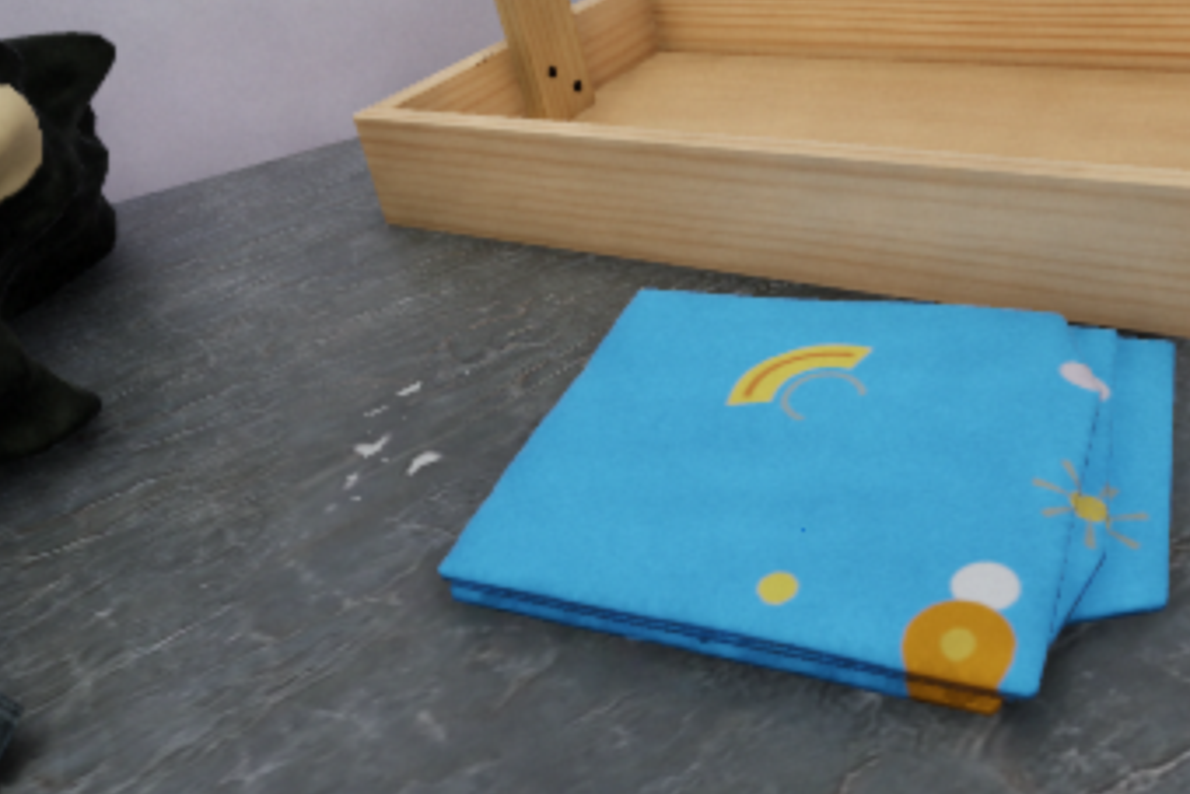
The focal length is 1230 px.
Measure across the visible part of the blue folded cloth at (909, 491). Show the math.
Actual span ≈ 18.6 cm
Opposite edges: (546, 416), (1168, 545)
Span in pixels = √((1168 - 546)² + (545 - 416)²) = 635 px
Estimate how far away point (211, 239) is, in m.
0.60
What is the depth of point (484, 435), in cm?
41.2
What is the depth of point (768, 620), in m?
0.30
